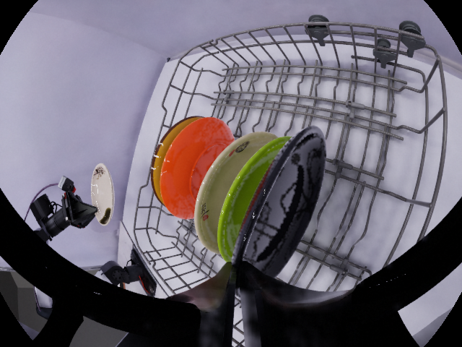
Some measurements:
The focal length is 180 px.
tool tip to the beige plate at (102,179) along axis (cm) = 26.8
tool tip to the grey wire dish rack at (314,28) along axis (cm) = 14.0
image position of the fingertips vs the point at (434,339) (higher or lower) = higher
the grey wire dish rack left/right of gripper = right
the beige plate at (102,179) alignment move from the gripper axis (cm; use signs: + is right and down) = -33.5, 7.7
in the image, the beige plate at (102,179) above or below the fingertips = above
